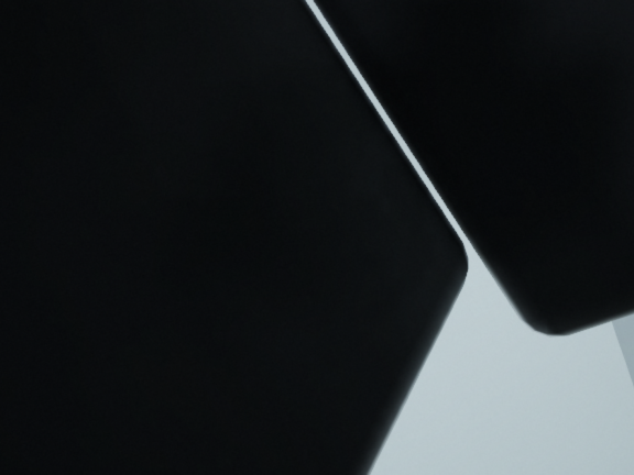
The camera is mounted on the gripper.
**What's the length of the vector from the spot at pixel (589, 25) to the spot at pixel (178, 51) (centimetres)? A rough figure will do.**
20 centimeters.

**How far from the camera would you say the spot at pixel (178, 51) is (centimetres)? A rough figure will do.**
44 centimeters.

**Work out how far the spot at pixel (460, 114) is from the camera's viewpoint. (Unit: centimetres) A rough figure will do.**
53 centimeters.

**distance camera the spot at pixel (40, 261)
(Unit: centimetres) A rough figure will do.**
34 centimeters.

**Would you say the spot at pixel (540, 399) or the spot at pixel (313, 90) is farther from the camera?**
The spot at pixel (540, 399).

